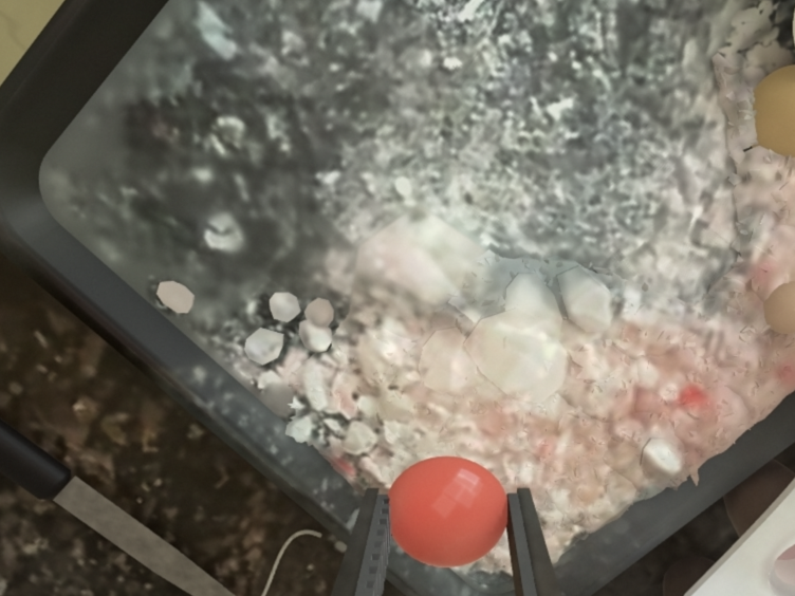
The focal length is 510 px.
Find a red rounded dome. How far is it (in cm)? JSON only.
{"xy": [442, 509], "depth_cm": 13.3}
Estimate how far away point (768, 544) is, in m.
0.191
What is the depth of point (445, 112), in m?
0.198
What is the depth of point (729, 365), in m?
0.217
